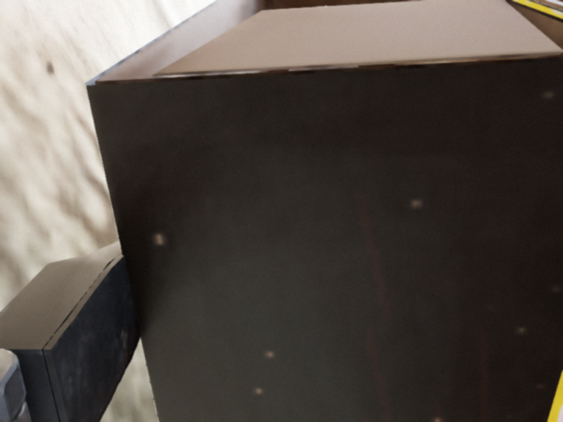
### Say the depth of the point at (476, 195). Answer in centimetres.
9.5 cm.

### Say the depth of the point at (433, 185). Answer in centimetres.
9.5 cm.

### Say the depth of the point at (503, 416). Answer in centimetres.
11.6 cm.

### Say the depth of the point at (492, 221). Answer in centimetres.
9.7 cm.

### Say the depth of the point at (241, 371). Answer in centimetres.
11.6 cm.

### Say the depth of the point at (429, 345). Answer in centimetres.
10.9 cm.

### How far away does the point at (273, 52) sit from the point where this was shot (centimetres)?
10.0 cm.

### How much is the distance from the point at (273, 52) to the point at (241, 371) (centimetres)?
6.3 cm.

